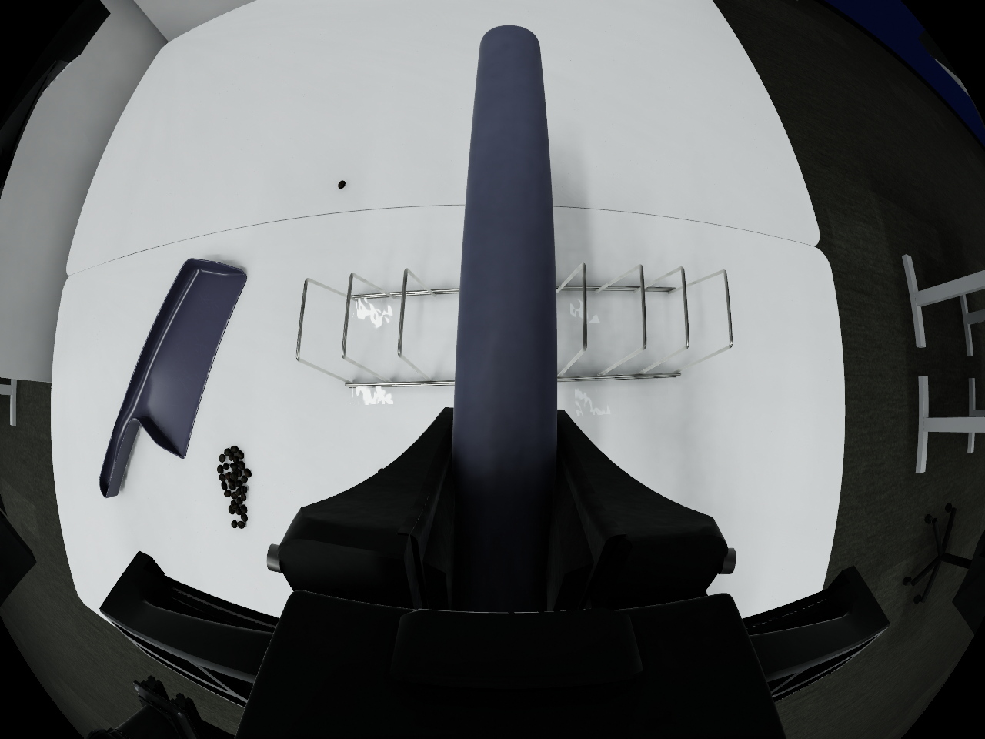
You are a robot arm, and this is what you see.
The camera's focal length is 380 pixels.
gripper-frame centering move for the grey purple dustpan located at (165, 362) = Left by 39cm, down by 6cm
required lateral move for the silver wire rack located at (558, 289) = Right
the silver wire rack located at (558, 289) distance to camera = 32cm
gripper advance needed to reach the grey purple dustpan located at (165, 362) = 19cm
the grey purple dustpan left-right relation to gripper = Left
